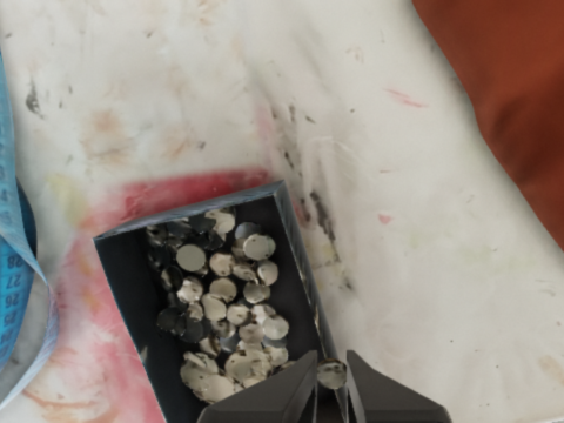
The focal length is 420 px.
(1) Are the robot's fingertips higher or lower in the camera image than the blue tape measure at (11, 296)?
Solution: Lower.
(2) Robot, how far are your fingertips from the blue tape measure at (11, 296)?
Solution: 0.161 meters.
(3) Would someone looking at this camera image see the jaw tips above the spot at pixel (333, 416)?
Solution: Yes.
